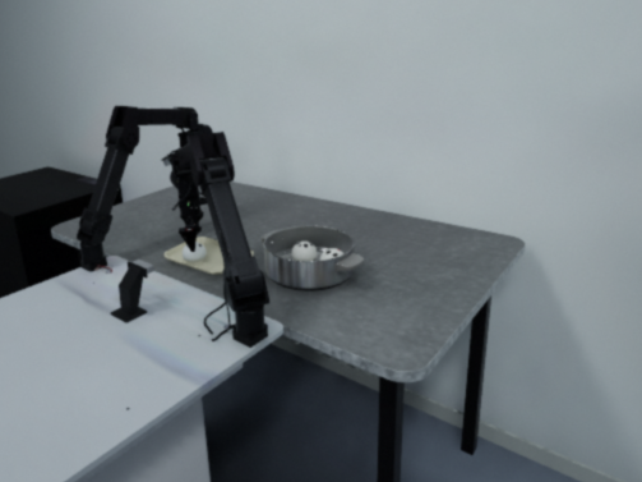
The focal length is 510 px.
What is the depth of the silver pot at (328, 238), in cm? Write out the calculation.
Real size ~ 23.2 cm
Edge pixels: (264, 262), (354, 254)
Apparent size = sqrt((354 - 264)**2 + (262 - 254)**2) = 90 px
Depth = focal length * real size / apparent size = 510 * 23.2 / 90 = 131.5 cm
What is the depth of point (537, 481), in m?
1.57
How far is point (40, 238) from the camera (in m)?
2.50
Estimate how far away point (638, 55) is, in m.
1.20
